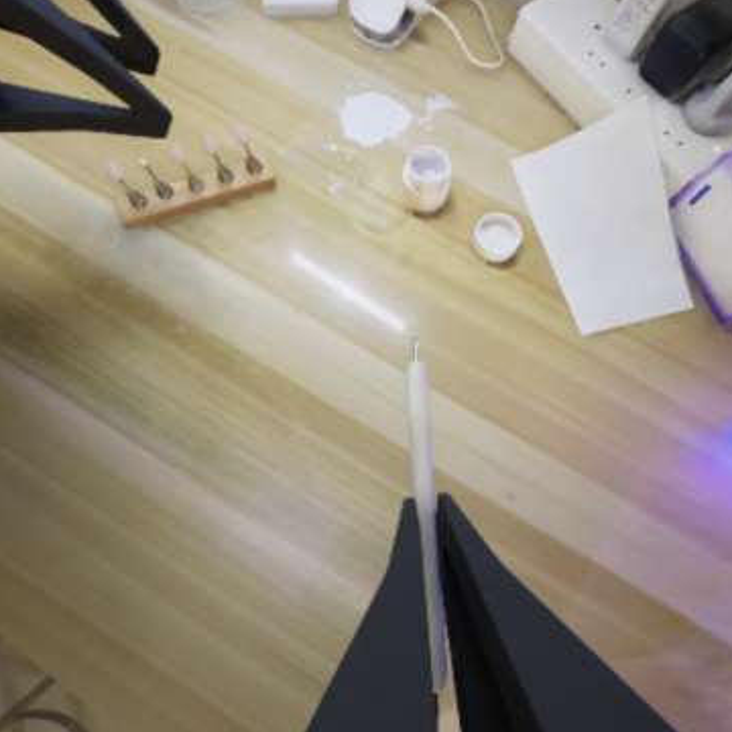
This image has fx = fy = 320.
please estimate depth for the spot at pixel (137, 554)
Answer in centimetres.
Answer:
Looking through the camera, the spot at pixel (137, 554) is about 19cm away.
Distance between the plug at (708, 110) and the white paper sheet at (608, 228) please
Answer in centimetres.
Answer:
Going straight from the plug at (708, 110) to the white paper sheet at (608, 228) covers 9cm.
How far from the white power strip at (580, 13) is the white phone charger at (629, 33) (centimetres)?
Answer:
The distance of the white phone charger at (629, 33) from the white power strip at (580, 13) is about 5cm.
Distance of the spot at pixel (385, 474) relative to the spot at pixel (480, 257) (centimetres)?
Answer:
The spot at pixel (480, 257) and the spot at pixel (385, 474) sit about 17cm from each other.
How far into the scene is the plug at (708, 110), counting from the camera (centimetres)?
Answer:
From the lens, the plug at (708, 110) is about 23cm away.
Can you tell me which is farther away, the white power strip at (580, 13) or the spot at pixel (657, 47)?
Answer:
Of the pair the white power strip at (580, 13) and the spot at pixel (657, 47), the one farther out is the white power strip at (580, 13).
